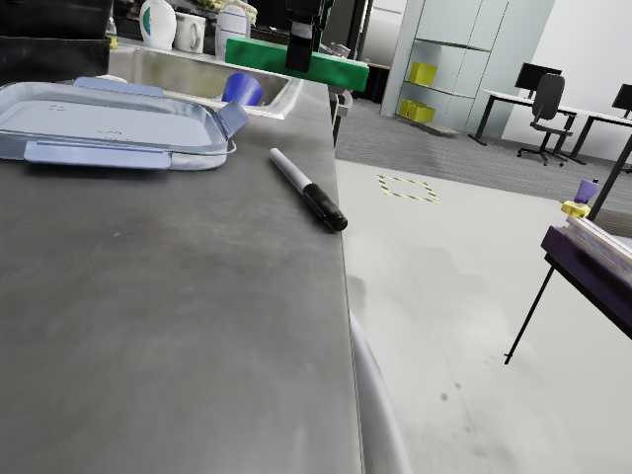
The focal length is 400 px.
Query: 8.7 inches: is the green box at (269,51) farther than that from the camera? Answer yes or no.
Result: yes
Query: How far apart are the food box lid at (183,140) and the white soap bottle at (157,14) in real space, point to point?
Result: around 31.5 inches
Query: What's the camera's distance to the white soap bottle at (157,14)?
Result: around 37.0 inches
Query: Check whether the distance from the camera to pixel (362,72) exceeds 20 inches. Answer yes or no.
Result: no
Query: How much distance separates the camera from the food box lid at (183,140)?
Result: around 12.9 inches
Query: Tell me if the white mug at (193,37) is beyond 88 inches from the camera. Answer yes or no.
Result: no
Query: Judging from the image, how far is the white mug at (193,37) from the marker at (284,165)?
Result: around 36.9 inches
